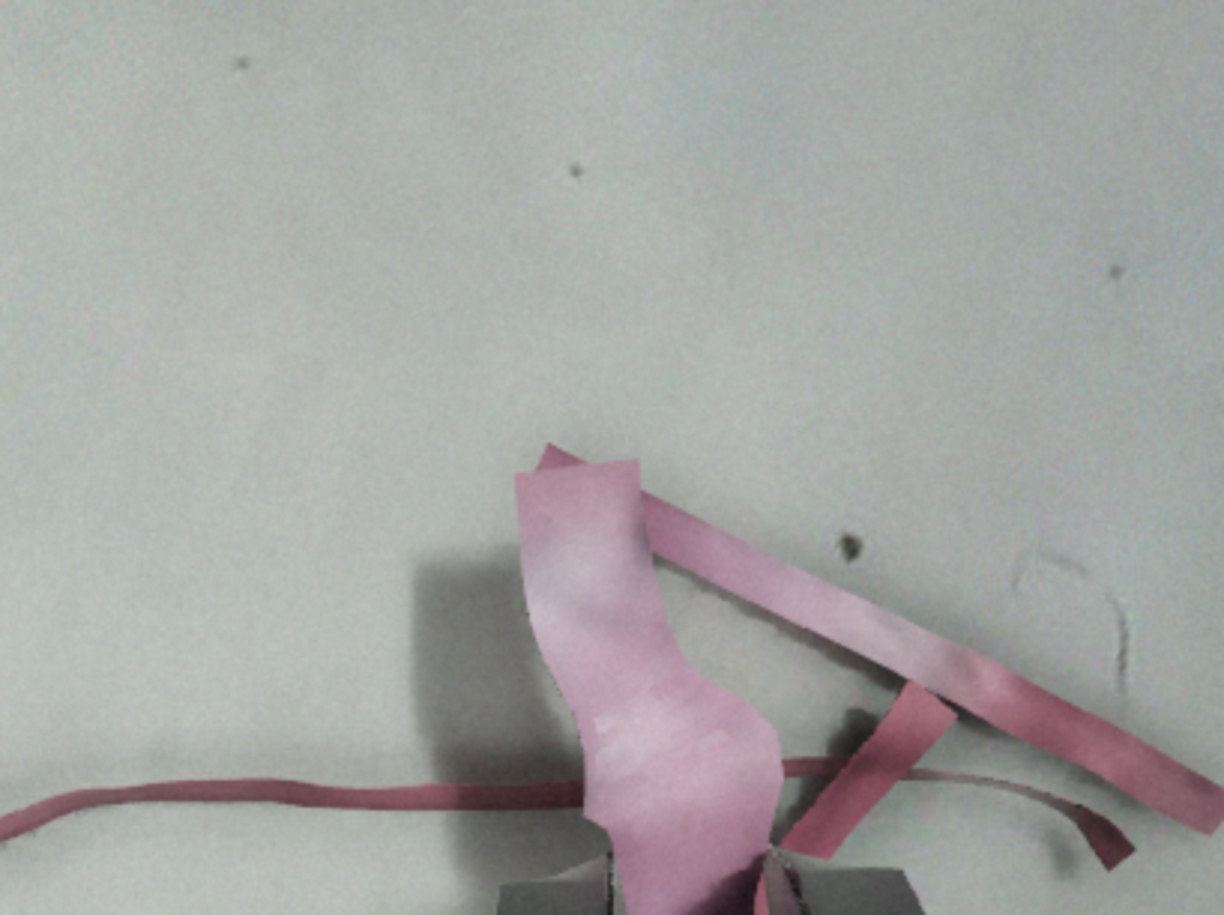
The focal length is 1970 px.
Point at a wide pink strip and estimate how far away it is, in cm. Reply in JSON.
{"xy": [707, 832], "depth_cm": 22.8}
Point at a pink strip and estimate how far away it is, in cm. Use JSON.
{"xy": [297, 793], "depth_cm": 27.3}
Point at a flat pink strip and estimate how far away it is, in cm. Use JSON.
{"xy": [1207, 805], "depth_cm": 27.5}
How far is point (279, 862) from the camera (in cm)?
27.9
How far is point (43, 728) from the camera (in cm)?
27.6
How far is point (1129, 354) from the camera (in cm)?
26.6
